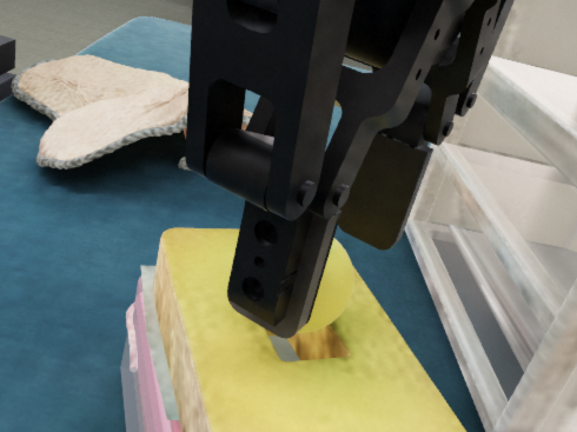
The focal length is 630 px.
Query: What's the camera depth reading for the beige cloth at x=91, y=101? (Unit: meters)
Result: 0.469
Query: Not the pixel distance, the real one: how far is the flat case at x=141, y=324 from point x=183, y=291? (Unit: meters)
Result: 0.036
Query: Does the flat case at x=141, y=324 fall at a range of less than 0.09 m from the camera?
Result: No
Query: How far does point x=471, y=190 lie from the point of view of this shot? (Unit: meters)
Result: 0.354
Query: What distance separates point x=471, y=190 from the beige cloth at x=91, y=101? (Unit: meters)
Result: 0.283
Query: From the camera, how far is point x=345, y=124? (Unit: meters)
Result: 0.131
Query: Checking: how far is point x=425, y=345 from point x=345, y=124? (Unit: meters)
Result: 0.231
